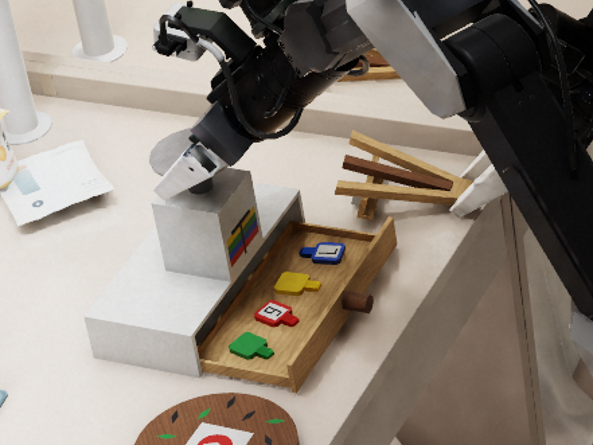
3D distance between point (133, 69) and the white flat packet @ (80, 182) (meters): 0.18
the red tag @ (276, 311) ↔ the box-shaped stand @ (188, 312) distance (meters): 0.08
the box-shaped stand @ (188, 312) camera depth (meters): 2.20
point (590, 36) depth (meters): 2.20
point (151, 253) depth from viewpoint (meters): 2.27
depth of the red tag @ (276, 311) (meters): 2.24
